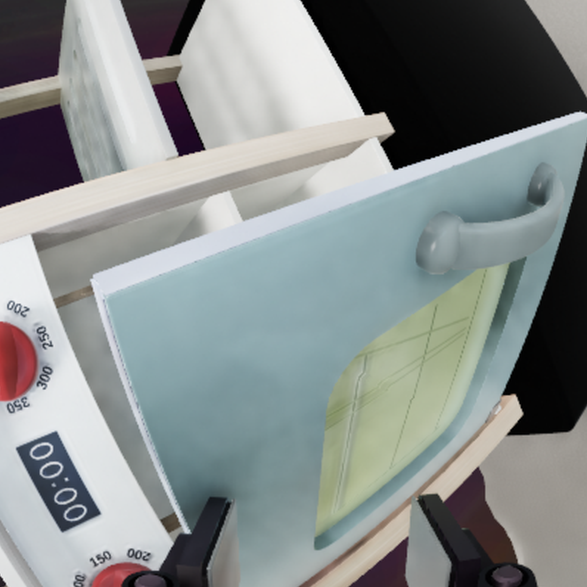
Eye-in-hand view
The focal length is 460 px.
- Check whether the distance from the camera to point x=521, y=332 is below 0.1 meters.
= No.
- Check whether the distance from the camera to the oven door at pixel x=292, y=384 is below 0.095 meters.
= No.
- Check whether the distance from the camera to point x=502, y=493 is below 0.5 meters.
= No.
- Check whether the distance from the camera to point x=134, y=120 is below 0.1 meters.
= No.
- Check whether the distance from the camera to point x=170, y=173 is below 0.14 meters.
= No.
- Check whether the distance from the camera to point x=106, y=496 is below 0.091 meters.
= No.
